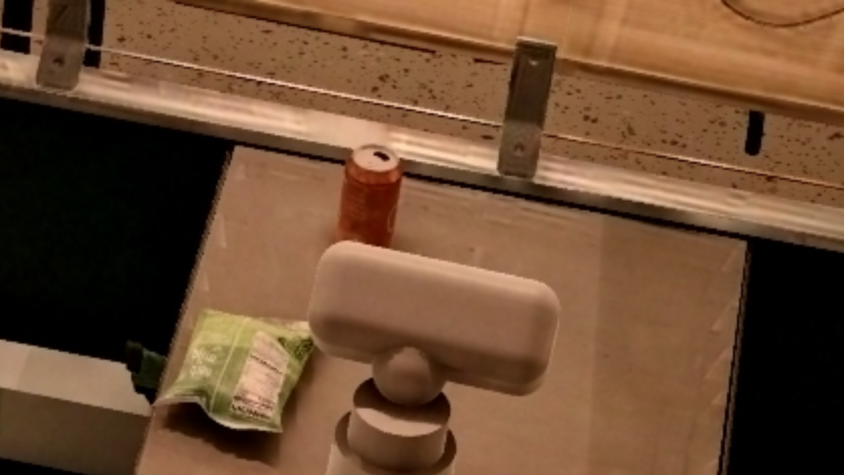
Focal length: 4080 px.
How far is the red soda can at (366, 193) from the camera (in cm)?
463.3
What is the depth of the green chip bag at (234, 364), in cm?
448.1
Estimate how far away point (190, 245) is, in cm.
514.7
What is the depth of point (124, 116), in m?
4.998
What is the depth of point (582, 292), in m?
4.677
